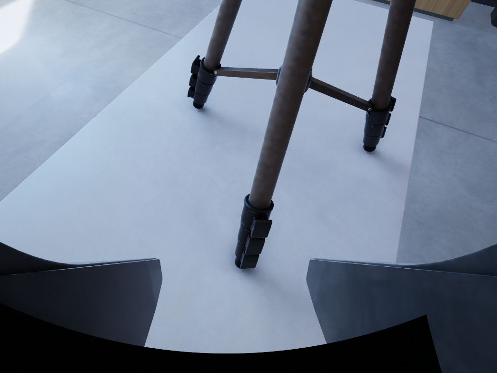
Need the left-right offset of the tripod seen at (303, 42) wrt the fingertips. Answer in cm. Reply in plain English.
The sideways correction needed to align the end effector with the tripod seen at (303, 42) is 4.2 centimetres right.
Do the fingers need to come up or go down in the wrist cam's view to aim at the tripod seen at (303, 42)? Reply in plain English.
For pointing at the tripod seen at (303, 42), the required shift in the wrist image is up.
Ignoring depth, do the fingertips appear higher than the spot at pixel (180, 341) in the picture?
Yes.
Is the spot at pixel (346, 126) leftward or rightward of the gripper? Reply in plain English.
To bring the tool in line with the spot at pixel (346, 126), nudge it right.
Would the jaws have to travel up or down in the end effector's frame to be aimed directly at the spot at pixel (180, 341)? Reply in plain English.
For pointing at the spot at pixel (180, 341), the required vertical shift in the gripper's own frame is down.
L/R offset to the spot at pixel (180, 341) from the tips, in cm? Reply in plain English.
Taken left-right from the claw, the spot at pixel (180, 341) is located 4.4 centimetres left.
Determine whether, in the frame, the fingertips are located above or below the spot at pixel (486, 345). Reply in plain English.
In the frame, the fingertips are above the spot at pixel (486, 345).
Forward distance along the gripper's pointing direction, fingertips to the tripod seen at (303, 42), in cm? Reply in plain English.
For the fingertips to be even with the tripod seen at (303, 42), the arm must advance 11.0 centimetres.
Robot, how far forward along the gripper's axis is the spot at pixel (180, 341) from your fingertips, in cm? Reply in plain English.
The gripper's remaining advance to be level with the spot at pixel (180, 341) is 7.5 centimetres.
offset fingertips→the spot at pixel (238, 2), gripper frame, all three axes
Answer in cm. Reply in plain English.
In the end effector's own frame, reaching the spot at pixel (238, 2) takes a move of 0.8 centimetres right, 9.2 centimetres up and 25.3 centimetres forward.
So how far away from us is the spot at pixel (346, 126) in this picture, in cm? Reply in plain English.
Looking through the camera, the spot at pixel (346, 126) is about 44.7 centimetres away.
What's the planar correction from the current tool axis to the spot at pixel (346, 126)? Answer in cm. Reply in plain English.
To line the gripper up with the spot at pixel (346, 126) in its own frame, it should move 17.1 centimetres right and 6.1 centimetres down.
